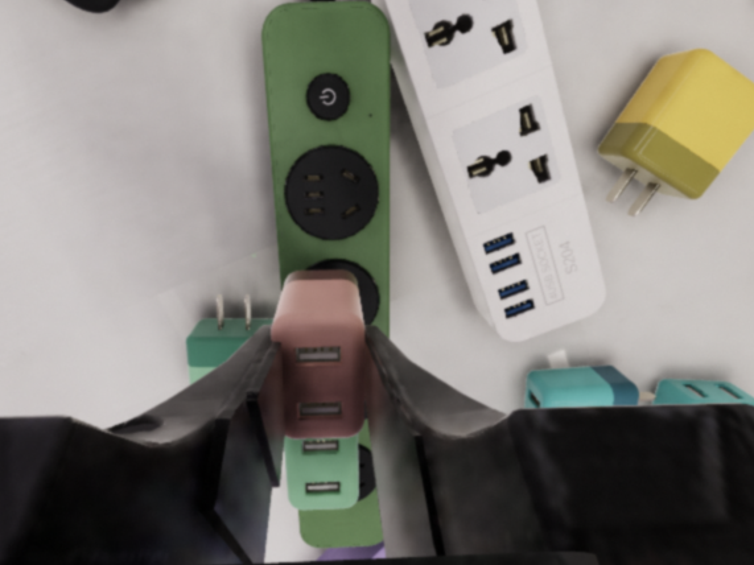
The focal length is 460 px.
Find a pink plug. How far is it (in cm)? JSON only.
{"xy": [336, 326], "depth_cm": 12.5}
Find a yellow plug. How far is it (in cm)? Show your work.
Position in the image: (692, 89)
Opposite edges: (627, 103), (720, 171)
Size in the image = sqrt((720 - 627)^2 + (171 - 103)^2) = 115 px
Actual size: about 4.5 cm
Depth = focal length * actual size / size in the image = 460 * 4.5 / 115 = 18.0 cm
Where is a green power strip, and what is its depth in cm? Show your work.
Position in the image: (317, 184)
Opposite edges: (271, 153), (389, 153)
Size in the image = 389 - 271 = 118 px
Actual size: about 4.5 cm
Depth = focal length * actual size / size in the image = 460 * 4.5 / 118 = 17.5 cm
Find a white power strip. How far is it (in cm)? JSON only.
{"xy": [448, 17], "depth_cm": 15.9}
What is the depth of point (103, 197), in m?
0.206
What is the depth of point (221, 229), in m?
0.212
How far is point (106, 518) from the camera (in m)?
0.041
